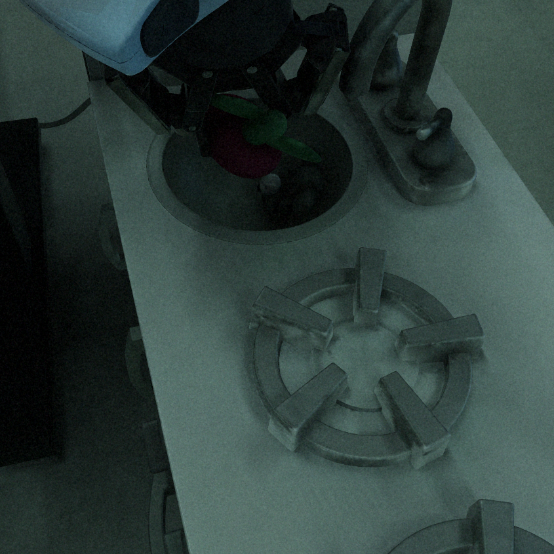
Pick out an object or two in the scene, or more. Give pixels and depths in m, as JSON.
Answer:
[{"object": "magenta vegetable toy", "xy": [254, 142], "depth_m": 0.429}, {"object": "toy tap knob", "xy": [429, 157], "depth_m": 0.471}]

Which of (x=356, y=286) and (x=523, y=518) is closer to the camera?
(x=523, y=518)

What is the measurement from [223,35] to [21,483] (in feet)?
2.183

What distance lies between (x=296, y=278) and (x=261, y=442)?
117 millimetres

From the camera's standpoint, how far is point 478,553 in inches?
12.56

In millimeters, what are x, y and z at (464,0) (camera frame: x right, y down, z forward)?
(413, -609, 1473)

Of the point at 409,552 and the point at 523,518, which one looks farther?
the point at 523,518

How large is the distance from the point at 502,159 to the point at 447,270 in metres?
0.125

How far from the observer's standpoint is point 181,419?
1.227 ft

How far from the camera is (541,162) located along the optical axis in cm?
117.0

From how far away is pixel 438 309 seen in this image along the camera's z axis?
1.359 ft

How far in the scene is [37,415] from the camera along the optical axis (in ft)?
2.599

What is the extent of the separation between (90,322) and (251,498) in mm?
639

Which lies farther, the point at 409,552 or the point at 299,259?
the point at 299,259

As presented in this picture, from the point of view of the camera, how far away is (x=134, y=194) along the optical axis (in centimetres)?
47.7

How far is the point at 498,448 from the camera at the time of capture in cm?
37.0

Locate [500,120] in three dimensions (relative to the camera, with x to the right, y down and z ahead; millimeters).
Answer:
(416, -291, 1235)

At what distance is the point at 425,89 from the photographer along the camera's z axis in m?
0.485
